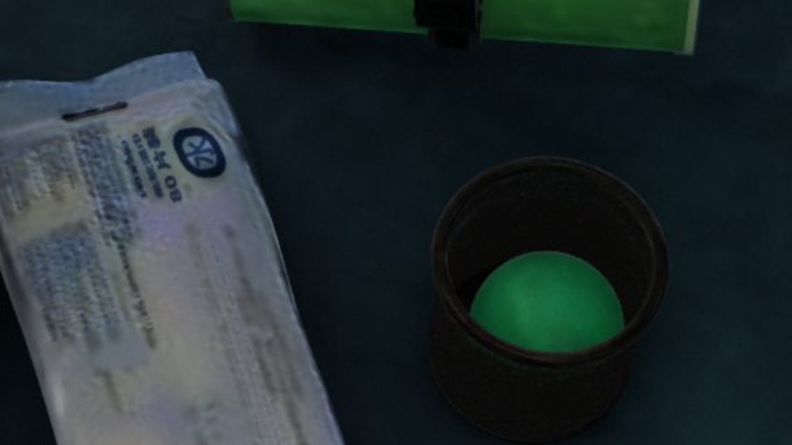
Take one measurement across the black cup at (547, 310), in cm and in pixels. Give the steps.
True size ≈ 12.1 cm
Endpoints: (541, 444), (555, 156)
Size in pixels = √((555 - 541)² + (444 - 156)²) = 288 px
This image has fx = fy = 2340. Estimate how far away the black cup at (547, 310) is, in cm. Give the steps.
Depth = focal length · true size / size in pixels = 2340 · 12.1 / 288 = 98.3 cm
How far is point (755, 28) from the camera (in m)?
1.058
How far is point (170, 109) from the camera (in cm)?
95.1
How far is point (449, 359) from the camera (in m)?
0.946
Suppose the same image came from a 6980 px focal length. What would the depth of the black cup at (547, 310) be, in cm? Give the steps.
Depth = focal length · true size / size in pixels = 6980 · 12.1 / 288 = 293.3 cm
